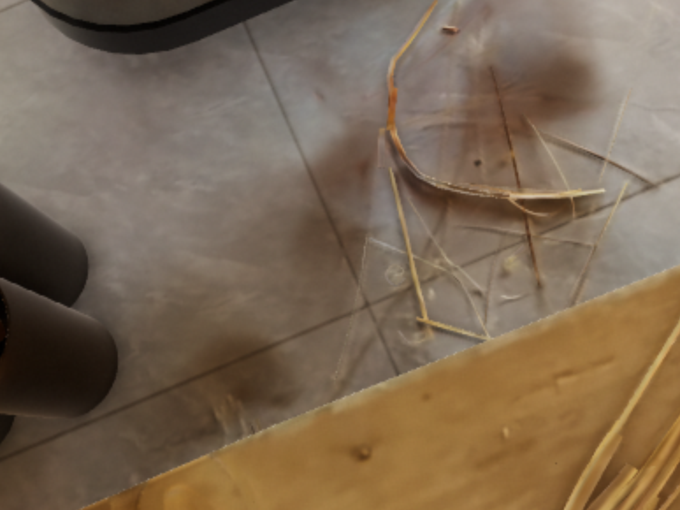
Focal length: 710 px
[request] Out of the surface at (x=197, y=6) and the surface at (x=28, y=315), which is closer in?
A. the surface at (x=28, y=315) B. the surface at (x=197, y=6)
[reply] A
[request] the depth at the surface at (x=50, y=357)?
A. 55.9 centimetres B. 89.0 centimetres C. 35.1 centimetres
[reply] A
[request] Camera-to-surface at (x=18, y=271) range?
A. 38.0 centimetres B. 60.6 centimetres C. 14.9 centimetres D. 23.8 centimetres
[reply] B
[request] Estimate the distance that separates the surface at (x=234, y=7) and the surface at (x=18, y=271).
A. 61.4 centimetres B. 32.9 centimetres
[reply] B
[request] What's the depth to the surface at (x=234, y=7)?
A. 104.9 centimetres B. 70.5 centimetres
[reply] B
